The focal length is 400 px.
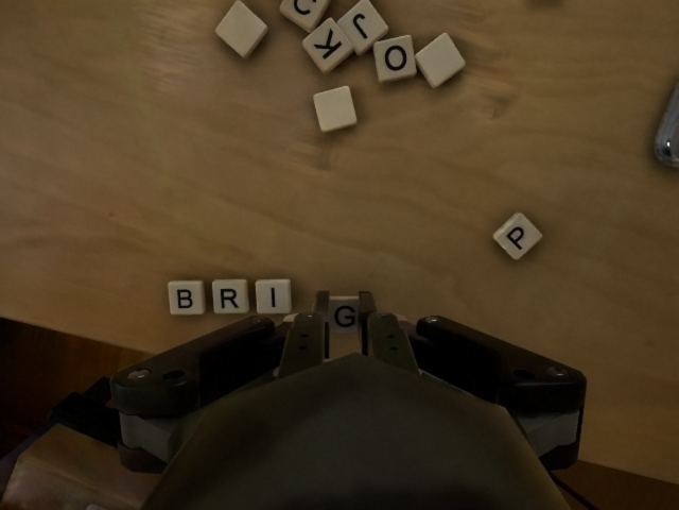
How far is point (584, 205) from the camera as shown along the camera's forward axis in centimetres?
21.3

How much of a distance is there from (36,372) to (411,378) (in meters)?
1.350

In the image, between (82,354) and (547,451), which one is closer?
(547,451)

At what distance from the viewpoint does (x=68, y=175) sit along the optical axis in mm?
213

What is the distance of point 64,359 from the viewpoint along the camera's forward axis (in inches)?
42.15

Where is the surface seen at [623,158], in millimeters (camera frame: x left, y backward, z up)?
(-149, -208, 50)

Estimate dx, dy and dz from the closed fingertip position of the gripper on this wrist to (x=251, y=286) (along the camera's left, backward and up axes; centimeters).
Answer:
(5.2, -2.3, 1.1)

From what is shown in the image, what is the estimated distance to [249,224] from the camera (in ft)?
0.712

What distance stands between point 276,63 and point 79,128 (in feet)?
0.360

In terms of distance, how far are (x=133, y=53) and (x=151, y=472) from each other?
0.639 feet

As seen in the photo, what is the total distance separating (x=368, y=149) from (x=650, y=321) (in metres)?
0.186

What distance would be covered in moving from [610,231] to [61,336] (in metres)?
1.247

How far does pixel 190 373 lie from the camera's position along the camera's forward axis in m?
0.109

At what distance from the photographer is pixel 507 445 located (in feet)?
0.175

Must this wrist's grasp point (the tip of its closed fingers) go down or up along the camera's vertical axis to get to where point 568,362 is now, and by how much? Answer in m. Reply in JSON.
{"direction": "down", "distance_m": 0.034}

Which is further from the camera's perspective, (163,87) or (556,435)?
(163,87)

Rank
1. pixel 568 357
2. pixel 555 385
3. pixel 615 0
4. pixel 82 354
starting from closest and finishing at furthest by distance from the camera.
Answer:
pixel 555 385 → pixel 615 0 → pixel 568 357 → pixel 82 354

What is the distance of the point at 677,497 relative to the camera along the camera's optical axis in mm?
1104

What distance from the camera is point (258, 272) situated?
8.73 inches

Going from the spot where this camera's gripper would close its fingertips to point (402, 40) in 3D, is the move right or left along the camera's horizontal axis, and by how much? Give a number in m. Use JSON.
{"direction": "right", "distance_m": 0.029}

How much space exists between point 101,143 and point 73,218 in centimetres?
4.4

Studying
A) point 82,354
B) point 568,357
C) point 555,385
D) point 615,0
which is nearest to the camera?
point 555,385

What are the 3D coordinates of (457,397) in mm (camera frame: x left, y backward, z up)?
(-19, -63, -23)

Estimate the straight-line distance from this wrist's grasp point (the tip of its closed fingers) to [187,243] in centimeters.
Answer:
9.5

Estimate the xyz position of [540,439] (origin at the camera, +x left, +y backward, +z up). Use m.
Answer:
(-0.051, -0.101, -0.047)

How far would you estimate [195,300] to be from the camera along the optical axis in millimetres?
220

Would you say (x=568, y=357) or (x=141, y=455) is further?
(x=568, y=357)
